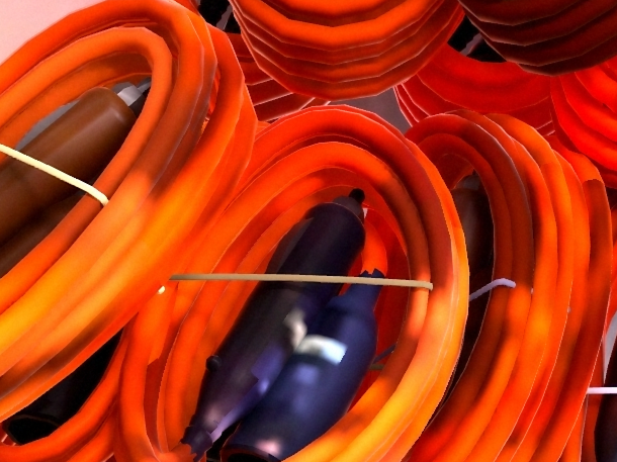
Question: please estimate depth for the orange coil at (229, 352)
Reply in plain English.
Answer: It's 73.5 cm away.

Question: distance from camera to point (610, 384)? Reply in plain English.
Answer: 78.2 cm.

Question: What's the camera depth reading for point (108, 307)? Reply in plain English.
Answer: I'd estimate 71.0 cm.

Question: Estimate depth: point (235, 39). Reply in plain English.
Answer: 84.8 cm or so.

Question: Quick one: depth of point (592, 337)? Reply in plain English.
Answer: Approximately 76.3 cm.

